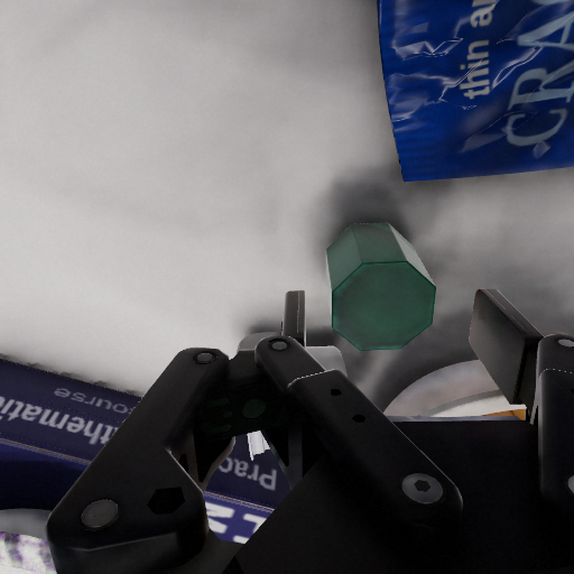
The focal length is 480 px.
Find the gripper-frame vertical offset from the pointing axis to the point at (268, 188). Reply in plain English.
The up/down move of the end effector in its own frame that lines it up with the point at (268, 188) is 35 millimetres up.
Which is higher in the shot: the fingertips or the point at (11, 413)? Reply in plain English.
The fingertips are higher in the shot.
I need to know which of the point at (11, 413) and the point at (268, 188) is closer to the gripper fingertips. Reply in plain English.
Comparing the point at (11, 413) with the point at (268, 188), the fingertips are nearer to the point at (268, 188).
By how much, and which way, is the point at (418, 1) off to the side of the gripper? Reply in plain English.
For the fingers to line up with the point at (418, 1), the hand should shift 3 millimetres right.
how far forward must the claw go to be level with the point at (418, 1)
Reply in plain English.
Only counting the approach direction, the point at (418, 1) is forward of the fingertip plane by 7 millimetres.
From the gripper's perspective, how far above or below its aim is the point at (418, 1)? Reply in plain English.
For the arm to point straight at the point at (418, 1), its up/down shift in the gripper's own frame is 96 millimetres up.
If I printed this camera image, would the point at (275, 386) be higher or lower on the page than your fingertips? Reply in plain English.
In the camera image, the point at (275, 386) appears lower than the fingertips.
